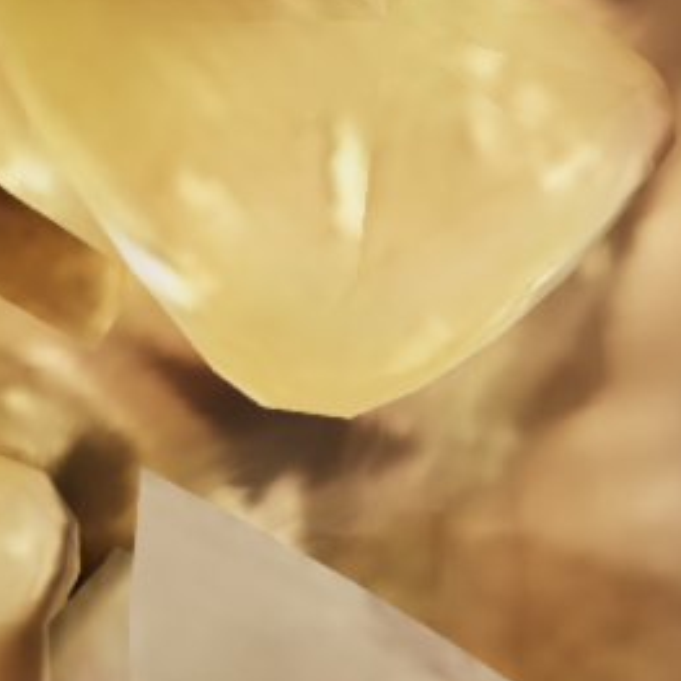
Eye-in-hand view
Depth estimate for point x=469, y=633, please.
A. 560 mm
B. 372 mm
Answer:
B
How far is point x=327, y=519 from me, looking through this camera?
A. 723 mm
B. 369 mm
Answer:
B
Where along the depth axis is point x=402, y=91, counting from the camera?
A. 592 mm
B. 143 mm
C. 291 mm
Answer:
C
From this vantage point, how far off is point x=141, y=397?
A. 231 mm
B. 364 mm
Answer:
B
